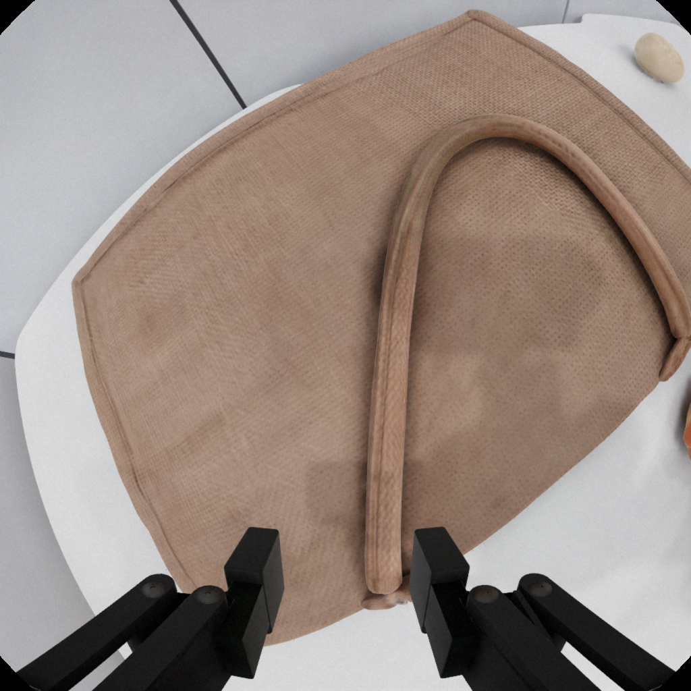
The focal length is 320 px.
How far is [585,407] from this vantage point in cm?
10.2

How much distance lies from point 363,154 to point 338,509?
0.551ft

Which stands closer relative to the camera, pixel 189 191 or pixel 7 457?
pixel 189 191

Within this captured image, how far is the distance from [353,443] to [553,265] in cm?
11.3

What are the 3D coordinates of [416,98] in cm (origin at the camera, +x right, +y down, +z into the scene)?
(4.1, -14.3, 14.4)

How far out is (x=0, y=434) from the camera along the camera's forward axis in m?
0.20

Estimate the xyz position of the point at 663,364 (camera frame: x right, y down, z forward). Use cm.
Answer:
(14.1, 0.9, 9.2)

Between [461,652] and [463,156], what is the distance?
0.18 meters

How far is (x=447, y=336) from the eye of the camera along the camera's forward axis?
12.4 centimetres

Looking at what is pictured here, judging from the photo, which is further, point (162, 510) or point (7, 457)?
point (7, 457)

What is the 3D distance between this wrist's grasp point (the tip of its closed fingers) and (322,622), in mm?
74

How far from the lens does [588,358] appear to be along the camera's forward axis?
104 mm

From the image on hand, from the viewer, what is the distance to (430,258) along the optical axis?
0.437 ft

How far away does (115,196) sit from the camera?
0.663 feet

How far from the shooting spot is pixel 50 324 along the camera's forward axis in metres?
0.21

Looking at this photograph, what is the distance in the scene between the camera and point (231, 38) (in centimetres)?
13.6

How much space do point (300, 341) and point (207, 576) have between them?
120 mm

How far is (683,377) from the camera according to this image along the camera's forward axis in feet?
0.35

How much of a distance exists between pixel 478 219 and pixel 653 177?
117 millimetres

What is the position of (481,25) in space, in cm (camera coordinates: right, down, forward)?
(9.7, -22.8, 13.1)

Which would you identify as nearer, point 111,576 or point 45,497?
point 111,576

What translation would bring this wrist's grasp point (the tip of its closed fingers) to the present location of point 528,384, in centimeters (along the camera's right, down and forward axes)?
(7.2, -3.6, 5.0)

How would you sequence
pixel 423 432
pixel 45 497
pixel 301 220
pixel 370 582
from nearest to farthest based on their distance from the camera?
1. pixel 370 582
2. pixel 423 432
3. pixel 301 220
4. pixel 45 497

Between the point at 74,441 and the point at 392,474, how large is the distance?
0.819 ft

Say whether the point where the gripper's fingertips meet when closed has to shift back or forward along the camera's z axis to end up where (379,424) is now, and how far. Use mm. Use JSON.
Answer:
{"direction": "forward", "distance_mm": 49}

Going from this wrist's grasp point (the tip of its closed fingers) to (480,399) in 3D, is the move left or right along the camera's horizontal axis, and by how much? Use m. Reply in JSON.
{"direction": "right", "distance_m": 0.052}

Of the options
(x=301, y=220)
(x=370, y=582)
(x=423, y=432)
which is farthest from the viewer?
(x=301, y=220)
